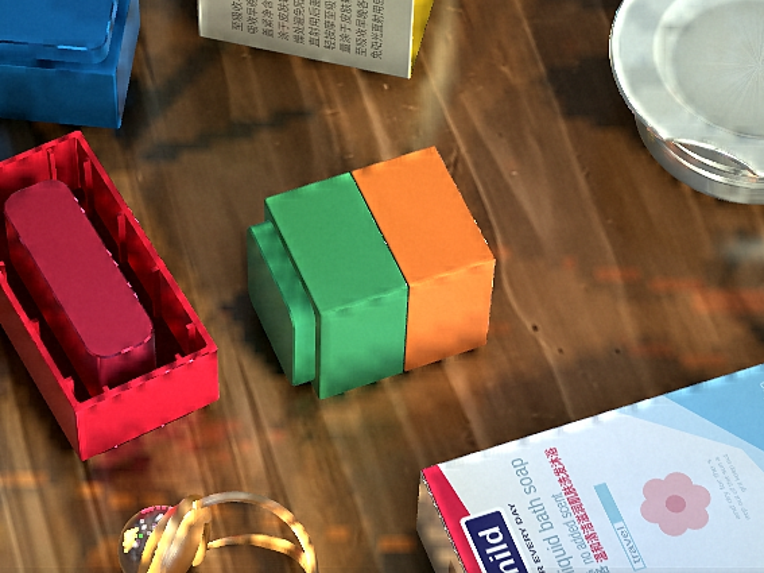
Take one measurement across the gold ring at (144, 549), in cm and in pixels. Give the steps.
Actual size ~ 3.6 cm
Edge pixels: (121, 532), (306, 532)
Size in pixels = 306 - 121 = 185 px
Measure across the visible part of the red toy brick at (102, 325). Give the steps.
Actual size ~ 6.7 cm
Edge pixels: (5, 159), (161, 426)
Size in pixels = sqrt((161 - 5)**2 + (426 - 159)**2) = 309 px
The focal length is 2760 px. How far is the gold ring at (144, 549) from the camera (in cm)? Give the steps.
Depth = focal length * actual size / size in pixels = 2760 * 3.6 / 185 = 53.7 cm
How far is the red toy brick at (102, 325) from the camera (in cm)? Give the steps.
Depth = focal length * actual size / size in pixels = 2760 * 6.7 / 309 = 59.8 cm
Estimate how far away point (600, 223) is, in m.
0.60
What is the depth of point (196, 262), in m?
0.59
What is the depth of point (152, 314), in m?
0.58
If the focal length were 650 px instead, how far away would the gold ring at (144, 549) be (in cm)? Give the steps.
Depth = focal length * actual size / size in pixels = 650 * 3.6 / 185 = 12.6 cm
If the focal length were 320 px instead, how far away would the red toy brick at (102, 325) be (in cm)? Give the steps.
Depth = focal length * actual size / size in pixels = 320 * 6.7 / 309 = 6.9 cm
